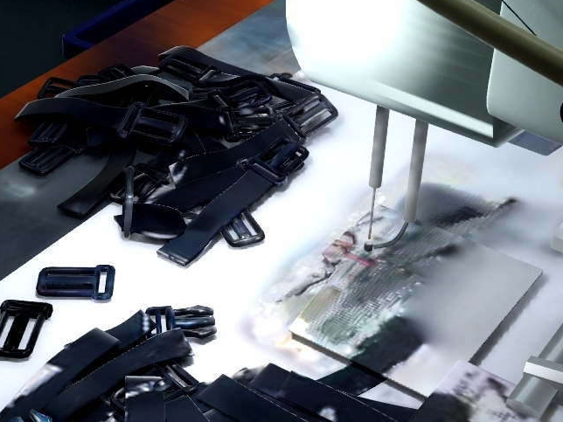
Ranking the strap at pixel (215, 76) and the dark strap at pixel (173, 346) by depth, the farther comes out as the strap.
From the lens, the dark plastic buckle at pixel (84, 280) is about 26 in away.
